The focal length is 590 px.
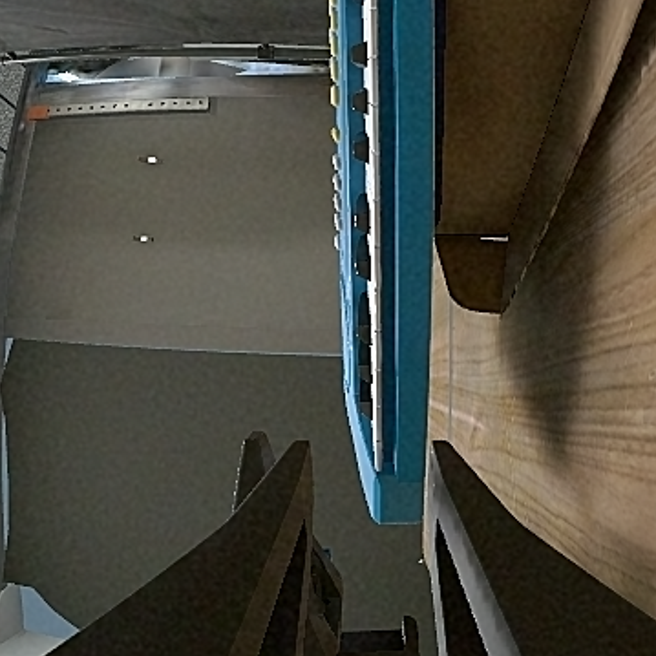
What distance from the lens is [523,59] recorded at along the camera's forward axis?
22.1 cm

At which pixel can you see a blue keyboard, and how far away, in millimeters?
[391,8], 177 millimeters

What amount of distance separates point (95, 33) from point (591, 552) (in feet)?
3.657

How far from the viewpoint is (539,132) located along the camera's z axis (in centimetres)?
26.1

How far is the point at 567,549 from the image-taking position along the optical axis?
9.19 inches

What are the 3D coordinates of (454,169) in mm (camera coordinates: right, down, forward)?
(65, -81, 290)

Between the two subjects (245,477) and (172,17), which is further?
(172,17)

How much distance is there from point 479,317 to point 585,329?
220mm

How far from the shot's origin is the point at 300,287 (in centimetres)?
199.9

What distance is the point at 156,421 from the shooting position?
1.959 meters

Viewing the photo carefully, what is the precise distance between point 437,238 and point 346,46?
14.9 cm

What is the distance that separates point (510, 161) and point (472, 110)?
0.044 meters

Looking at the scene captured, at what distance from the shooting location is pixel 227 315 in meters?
2.003

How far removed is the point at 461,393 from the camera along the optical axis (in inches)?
20.49

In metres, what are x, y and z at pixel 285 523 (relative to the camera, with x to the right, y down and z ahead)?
(-0.006, 0.027, 0.078)

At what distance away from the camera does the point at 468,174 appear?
0.961 feet

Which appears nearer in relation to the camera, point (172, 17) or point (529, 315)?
point (529, 315)

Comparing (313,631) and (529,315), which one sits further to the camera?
(529,315)
